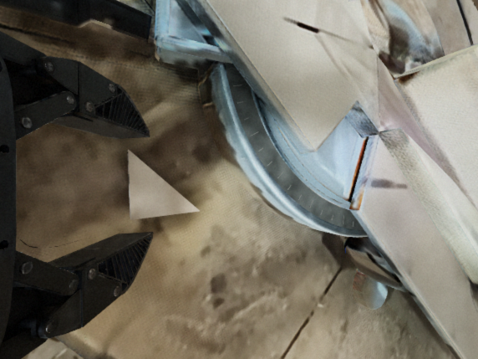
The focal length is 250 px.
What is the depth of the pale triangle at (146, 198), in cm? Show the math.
True span ~ 3.5 cm
Edges: (130, 218), (163, 179)
Apparent span = sqrt((163 - 130)**2 + (218 - 179)**2) = 51 px
Distance = focal length * true span / apparent span = 250 * 3.5 / 51 = 17.2 cm
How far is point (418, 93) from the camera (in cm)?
22.6
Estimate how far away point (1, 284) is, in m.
0.063
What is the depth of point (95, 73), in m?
0.126
